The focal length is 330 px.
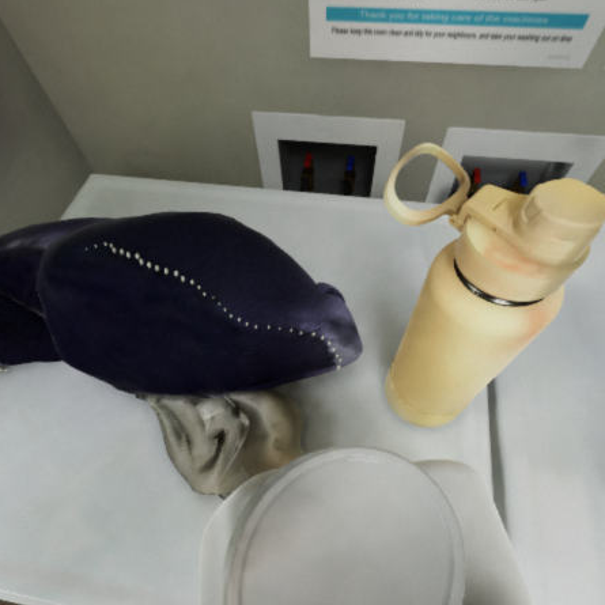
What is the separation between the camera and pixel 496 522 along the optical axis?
0.383ft

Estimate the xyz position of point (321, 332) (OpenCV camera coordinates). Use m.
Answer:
(0.020, 0.039, 0.350)

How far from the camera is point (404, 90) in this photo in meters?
0.651

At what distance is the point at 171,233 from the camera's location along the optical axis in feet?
1.163

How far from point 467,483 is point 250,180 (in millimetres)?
791

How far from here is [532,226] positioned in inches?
7.50

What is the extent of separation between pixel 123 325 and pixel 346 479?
331 millimetres

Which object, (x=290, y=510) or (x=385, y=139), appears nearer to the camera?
(x=290, y=510)

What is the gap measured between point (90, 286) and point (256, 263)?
0.530 feet

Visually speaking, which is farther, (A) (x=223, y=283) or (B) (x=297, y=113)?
(B) (x=297, y=113)

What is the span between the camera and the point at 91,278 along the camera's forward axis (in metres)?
0.344

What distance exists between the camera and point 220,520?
0.456 ft

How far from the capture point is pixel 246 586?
0.187 feet

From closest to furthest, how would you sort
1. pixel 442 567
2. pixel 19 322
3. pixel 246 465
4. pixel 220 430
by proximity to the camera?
1. pixel 442 567
2. pixel 246 465
3. pixel 220 430
4. pixel 19 322

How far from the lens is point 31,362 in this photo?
442mm

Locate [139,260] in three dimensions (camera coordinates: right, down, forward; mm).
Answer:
(-152, -29, 338)

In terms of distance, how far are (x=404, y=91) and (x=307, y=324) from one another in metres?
0.490
